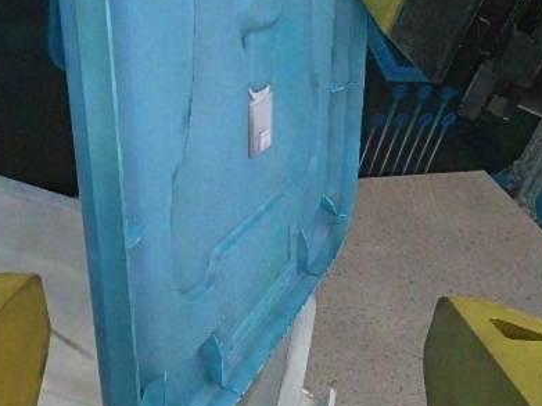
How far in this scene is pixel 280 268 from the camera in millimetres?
334

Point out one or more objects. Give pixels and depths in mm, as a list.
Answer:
- blue plastic bin lid (186, 71): 214 mm

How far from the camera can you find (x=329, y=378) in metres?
0.61

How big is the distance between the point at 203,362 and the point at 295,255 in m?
0.10

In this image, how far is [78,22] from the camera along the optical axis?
157mm

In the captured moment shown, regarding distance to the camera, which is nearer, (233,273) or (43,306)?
(43,306)

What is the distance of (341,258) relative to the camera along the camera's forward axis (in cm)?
74.9

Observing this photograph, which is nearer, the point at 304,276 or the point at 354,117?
the point at 304,276

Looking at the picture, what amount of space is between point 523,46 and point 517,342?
259 millimetres

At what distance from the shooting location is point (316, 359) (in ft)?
2.06

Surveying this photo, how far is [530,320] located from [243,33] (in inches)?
7.63

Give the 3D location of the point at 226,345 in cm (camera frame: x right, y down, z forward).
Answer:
(-1.9, 6.0, 28.2)

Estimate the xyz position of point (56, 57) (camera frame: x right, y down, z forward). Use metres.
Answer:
(-0.200, -0.136, 0.630)

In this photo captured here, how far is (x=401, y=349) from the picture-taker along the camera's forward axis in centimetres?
66.2

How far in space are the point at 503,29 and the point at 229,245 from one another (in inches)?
6.86

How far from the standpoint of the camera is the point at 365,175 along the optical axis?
89.2cm

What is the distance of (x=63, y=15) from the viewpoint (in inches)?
6.33
